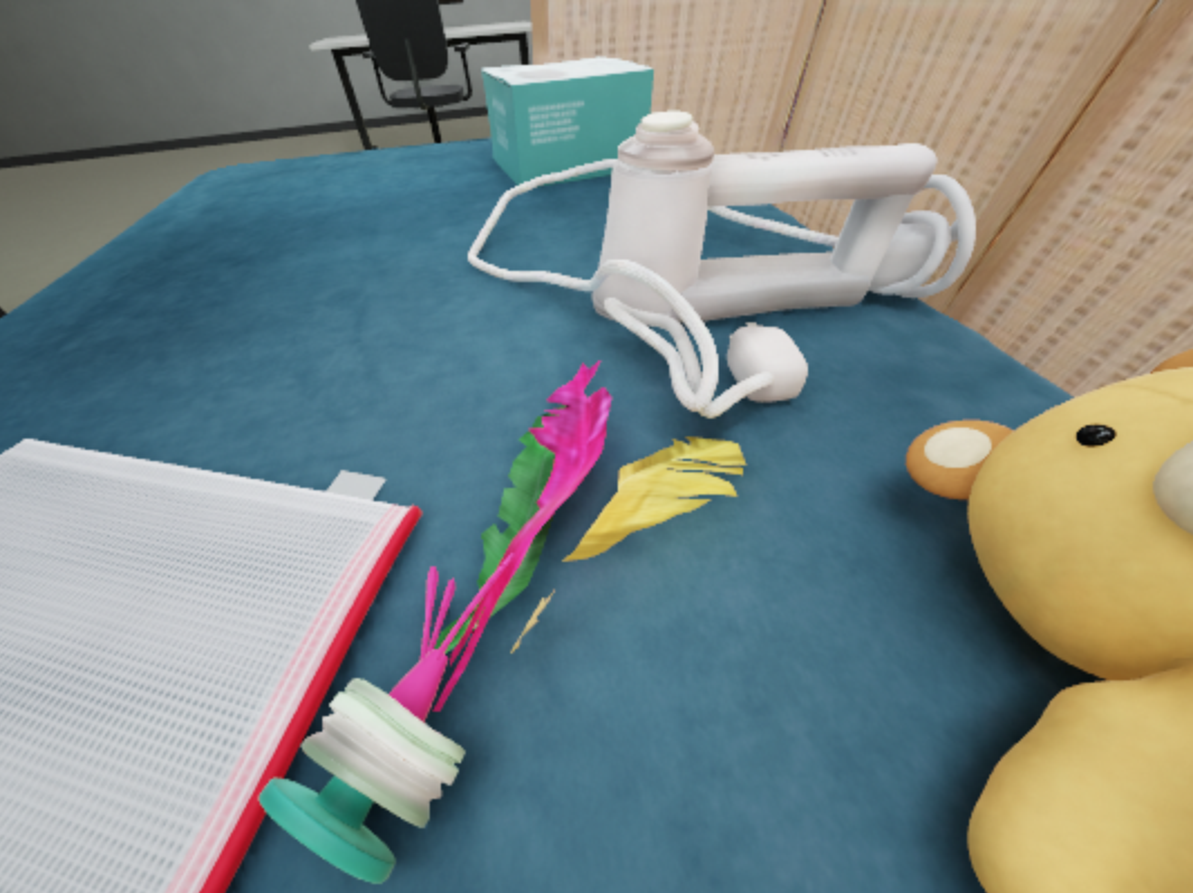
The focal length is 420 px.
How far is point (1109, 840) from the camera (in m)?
0.086
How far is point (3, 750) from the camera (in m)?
0.132
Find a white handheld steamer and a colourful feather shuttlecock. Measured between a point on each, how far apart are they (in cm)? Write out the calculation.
White handheld steamer: pixel (650, 227), depth ≈ 24.4 cm
Colourful feather shuttlecock: pixel (352, 741), depth ≈ 10.2 cm
Difference across the image ≈ 22.5 cm
Depth difference = 24.4 - 10.2 = 14.2 cm
Distance = sqrt(difference across the image^2 + depth difference^2) = sqrt(22.5^2 + 14.2^2) = 26.6 cm
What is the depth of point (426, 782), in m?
0.105
